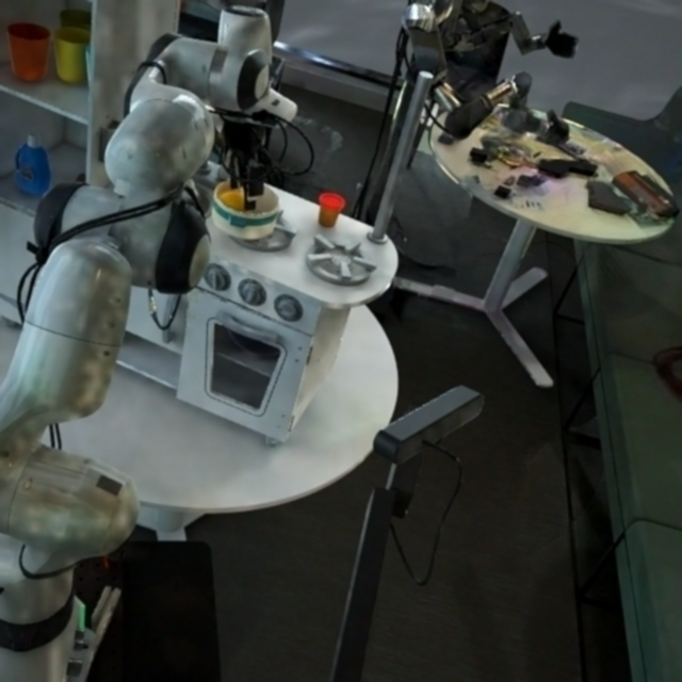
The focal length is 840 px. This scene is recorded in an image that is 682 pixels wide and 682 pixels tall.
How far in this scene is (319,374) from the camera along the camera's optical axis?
1.842 metres

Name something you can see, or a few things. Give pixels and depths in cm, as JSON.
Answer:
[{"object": "blue detergent bottle", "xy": [28, 160], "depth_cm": 166.8}]

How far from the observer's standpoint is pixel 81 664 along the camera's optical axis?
1.145 m

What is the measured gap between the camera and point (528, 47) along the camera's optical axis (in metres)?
3.088

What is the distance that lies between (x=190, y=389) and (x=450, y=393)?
90.6 cm

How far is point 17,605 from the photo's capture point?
1.041 metres

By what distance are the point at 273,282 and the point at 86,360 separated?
24.94 inches

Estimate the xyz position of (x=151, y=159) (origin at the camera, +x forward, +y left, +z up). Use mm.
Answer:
(1012, 227, 218)

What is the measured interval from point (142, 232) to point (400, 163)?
28.40 inches

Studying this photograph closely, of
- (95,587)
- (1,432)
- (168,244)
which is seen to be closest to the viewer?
(1,432)

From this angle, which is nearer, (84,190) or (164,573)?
(84,190)

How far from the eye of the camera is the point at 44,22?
1.669 metres

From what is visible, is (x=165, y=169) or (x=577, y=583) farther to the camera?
(x=577, y=583)

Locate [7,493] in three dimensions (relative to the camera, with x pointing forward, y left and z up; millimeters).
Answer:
(935, 368, -169)

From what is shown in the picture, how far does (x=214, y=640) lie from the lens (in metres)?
1.310

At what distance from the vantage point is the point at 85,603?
4.242ft

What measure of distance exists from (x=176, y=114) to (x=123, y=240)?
0.181 meters

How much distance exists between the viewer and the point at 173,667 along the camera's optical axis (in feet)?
4.139
